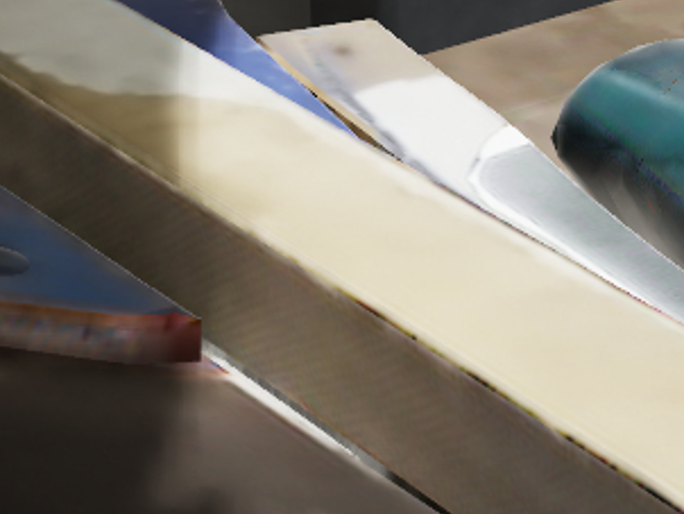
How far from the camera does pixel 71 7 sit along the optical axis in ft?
1.287

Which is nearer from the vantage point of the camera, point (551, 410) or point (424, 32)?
point (551, 410)

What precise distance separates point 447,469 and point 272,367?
36 mm

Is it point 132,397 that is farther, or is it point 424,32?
point 424,32

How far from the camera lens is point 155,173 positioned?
351 mm

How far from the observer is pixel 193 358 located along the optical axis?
0.330m

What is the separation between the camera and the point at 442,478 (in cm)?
31.8

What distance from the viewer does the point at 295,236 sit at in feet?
1.095

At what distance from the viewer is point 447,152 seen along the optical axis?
44.6cm

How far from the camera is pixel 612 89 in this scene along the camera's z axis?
0.440 m

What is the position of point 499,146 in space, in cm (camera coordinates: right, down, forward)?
(2.8, -2.0, 44.7)

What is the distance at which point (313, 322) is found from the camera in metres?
0.331

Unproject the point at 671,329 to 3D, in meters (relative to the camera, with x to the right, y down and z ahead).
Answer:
(0.041, 0.009, 0.311)

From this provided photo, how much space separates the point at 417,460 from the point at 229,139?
6.1cm

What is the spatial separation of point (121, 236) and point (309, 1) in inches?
11.54

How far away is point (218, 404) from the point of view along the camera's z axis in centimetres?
32.1

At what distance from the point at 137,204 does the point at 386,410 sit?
56 mm

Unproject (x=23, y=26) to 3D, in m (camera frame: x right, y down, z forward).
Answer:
(-0.049, -0.036, 0.388)
